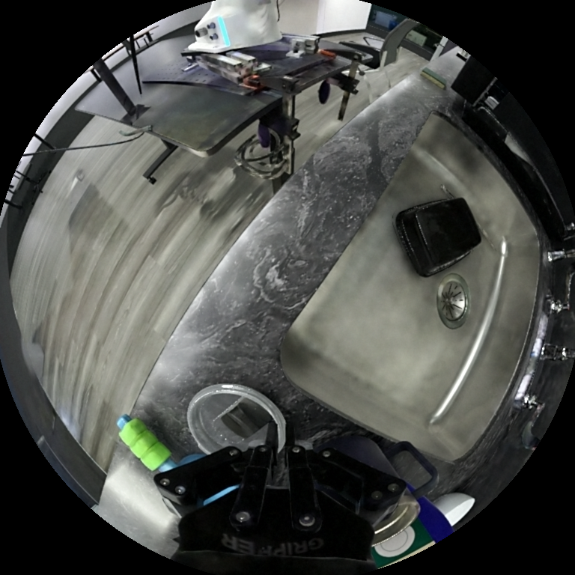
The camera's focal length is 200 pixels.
What's the distance to the sink strainer at (x=452, y=309) from the camera position? Answer in a sentence. The estimated depth of the sink strainer at (x=452, y=309) from the camera is 342 millimeters.
Tell me how far into the scene the office chair at (x=359, y=72) sits, measured from the camera. Answer in a sentence. From the lens, the office chair at (x=359, y=72) is about 803 millimeters away.
What distance separates the black tray at (x=425, y=246) from the camera? Answer in a sentence. From the viewpoint of this photo, the black tray at (x=425, y=246) is 288 millimeters away.
